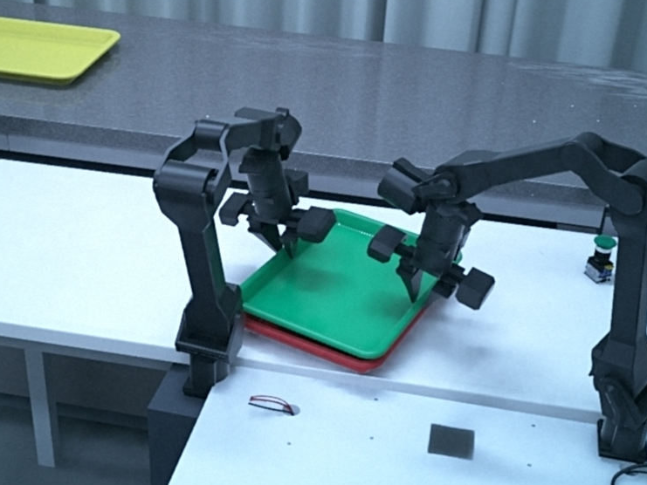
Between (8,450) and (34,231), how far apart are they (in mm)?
803

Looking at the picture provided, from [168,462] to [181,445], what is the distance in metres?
0.044

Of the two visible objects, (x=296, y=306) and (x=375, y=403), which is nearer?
(x=375, y=403)

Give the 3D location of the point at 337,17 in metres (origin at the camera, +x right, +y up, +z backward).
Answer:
(0.035, 0.562, -2.431)

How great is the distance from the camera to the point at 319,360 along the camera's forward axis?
4.740 ft

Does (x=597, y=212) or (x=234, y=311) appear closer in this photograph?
(x=234, y=311)

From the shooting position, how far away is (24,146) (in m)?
1.953

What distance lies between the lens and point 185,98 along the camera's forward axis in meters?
2.013

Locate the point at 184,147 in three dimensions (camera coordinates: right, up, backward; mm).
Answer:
(-176, 120, -1237)

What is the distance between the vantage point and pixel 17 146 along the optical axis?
76.97 inches

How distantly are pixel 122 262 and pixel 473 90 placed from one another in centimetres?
90.2

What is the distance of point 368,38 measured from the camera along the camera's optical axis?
2.443 meters

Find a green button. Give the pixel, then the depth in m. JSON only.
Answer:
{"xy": [602, 249], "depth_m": 1.642}

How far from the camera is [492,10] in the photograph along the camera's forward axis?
92.33 inches

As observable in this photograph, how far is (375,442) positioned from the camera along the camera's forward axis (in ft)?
4.334

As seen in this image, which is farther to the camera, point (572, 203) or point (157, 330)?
point (572, 203)

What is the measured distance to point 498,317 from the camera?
156.8 centimetres

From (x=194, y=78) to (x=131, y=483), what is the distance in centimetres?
92.4
